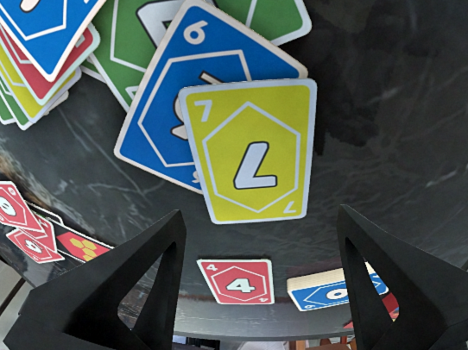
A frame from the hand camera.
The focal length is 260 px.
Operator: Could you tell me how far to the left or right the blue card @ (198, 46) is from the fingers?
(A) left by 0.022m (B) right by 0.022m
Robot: (A)
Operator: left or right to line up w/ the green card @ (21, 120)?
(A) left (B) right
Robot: (A)
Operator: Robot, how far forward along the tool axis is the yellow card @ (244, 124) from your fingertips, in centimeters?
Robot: 1.6cm
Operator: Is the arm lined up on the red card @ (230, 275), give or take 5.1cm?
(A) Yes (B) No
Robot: (B)
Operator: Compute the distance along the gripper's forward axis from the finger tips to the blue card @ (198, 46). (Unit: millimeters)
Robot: 12mm
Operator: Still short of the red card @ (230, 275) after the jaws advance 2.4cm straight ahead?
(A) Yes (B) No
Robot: (A)
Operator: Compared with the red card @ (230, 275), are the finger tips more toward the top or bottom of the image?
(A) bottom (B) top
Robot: (B)
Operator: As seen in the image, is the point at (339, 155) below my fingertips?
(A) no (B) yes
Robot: (A)
